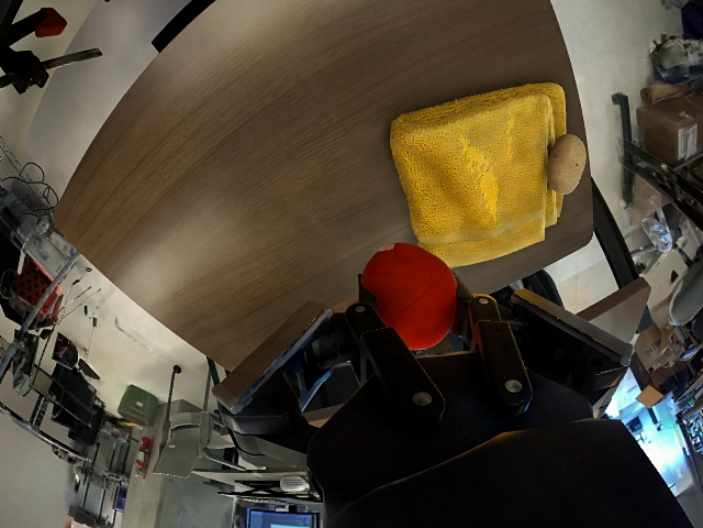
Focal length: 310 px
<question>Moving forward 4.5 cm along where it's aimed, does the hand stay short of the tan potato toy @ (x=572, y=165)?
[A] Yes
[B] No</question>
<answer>[A] Yes</answer>
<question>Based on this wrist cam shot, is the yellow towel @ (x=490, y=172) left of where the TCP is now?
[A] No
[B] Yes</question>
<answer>[A] No</answer>
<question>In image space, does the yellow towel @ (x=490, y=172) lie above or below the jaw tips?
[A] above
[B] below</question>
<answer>[A] above</answer>
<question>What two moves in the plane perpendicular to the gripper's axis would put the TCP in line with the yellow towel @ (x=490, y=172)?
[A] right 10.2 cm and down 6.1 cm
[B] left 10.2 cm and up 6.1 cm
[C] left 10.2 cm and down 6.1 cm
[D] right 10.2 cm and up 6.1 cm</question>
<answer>[D] right 10.2 cm and up 6.1 cm</answer>
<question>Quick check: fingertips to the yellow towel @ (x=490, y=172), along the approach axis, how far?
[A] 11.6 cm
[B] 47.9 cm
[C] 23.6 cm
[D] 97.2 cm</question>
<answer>[A] 11.6 cm</answer>
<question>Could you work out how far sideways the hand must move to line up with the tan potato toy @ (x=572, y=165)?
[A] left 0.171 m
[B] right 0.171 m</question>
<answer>[B] right 0.171 m</answer>
